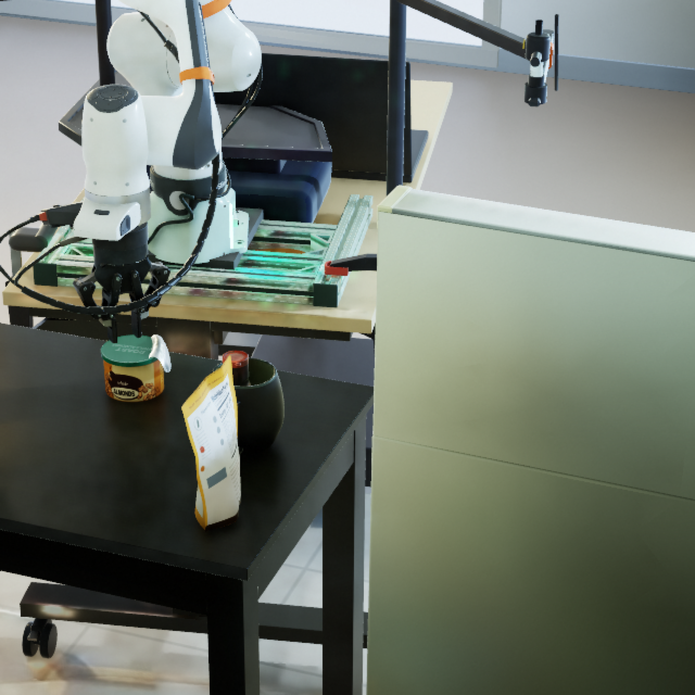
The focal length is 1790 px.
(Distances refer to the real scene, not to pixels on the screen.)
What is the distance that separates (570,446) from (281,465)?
0.46m

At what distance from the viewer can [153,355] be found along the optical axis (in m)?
2.54

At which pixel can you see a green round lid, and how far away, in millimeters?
[136, 348], 2567 millimeters

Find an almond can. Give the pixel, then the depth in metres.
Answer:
[124,384], 2.547 metres

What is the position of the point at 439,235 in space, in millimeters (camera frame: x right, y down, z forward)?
(105, -128, 2048)

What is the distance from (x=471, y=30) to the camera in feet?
9.19

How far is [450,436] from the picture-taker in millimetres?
2160

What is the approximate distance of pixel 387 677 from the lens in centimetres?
235.6

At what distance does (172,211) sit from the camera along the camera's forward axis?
2.87m

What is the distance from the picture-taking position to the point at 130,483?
2360 mm

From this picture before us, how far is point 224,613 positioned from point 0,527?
0.31 m

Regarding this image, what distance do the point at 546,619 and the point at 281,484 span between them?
0.39 metres

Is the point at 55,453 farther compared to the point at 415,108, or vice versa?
the point at 415,108

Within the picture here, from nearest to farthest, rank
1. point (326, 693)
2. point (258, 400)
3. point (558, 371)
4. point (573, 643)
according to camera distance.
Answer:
point (558, 371), point (573, 643), point (258, 400), point (326, 693)

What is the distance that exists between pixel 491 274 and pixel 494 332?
74mm

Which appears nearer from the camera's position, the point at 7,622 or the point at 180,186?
the point at 180,186

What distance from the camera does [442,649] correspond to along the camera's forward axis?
2304 millimetres

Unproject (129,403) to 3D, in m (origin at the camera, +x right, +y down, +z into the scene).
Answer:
(-0.310, 0.080, 2.557)

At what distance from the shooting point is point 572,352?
2052 millimetres
